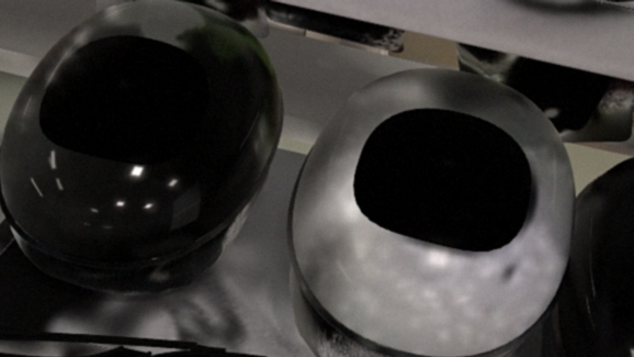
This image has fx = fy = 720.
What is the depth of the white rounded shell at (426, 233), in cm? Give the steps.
True size ≈ 30.3 cm
Edges: (304, 160), (552, 309)
Size in the image = √((552 - 304)² + (309 - 160)²) = 289 px
Depth = focal length · true size / size in the image = 720 · 30.3 / 289 = 75.5 cm
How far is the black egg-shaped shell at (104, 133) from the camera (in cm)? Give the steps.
True size ≈ 29.5 cm
Edges: (14, 103), (263, 186)
Size in the image = √((263 - 14)² + (186 - 103)²) = 262 px
Depth = focal length · true size / size in the image = 720 · 29.5 / 262 = 81.1 cm
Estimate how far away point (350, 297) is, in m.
0.688
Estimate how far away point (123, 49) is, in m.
0.818
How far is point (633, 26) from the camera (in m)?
0.514
